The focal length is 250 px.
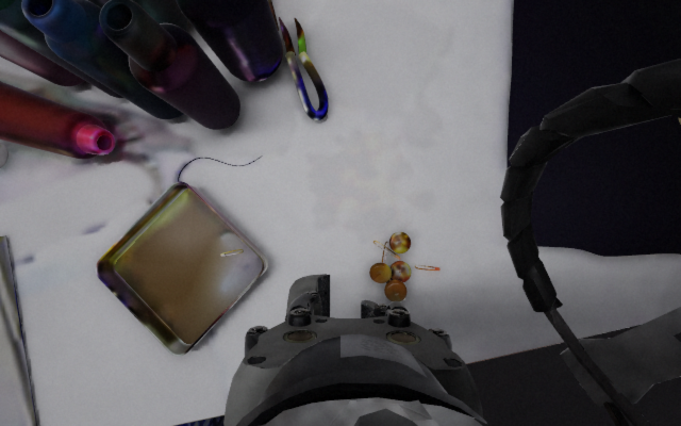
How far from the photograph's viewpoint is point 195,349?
234 millimetres

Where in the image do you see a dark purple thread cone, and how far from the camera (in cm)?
(147, 44), 14.5 cm

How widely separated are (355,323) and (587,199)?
24.1 cm

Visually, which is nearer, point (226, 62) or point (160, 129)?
point (226, 62)

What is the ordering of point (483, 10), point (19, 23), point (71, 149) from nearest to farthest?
1. point (19, 23)
2. point (71, 149)
3. point (483, 10)

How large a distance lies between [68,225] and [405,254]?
1.068ft

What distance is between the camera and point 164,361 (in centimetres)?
23.5

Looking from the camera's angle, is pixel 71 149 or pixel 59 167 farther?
pixel 59 167

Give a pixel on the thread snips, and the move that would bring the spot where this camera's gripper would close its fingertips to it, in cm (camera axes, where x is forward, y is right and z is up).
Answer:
[311, 67], offset (4.4, -3.1, 21.1)

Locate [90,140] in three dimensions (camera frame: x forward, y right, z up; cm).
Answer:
(21.7, -21.4, 6.3)

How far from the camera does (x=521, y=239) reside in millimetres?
68

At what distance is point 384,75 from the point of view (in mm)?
243

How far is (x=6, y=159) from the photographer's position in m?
0.250

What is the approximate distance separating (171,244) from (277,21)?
23.8cm

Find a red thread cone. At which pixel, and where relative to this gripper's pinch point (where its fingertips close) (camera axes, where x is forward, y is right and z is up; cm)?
(75, 141), offset (2.2, -23.0, 13.6)

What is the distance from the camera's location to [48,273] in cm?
24.3

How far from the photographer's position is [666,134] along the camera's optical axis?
20.9 centimetres

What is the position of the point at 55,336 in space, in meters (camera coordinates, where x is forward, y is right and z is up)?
(0.240, -0.270, -0.117)

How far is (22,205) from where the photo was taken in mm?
248

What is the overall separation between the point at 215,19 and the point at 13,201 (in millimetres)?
278
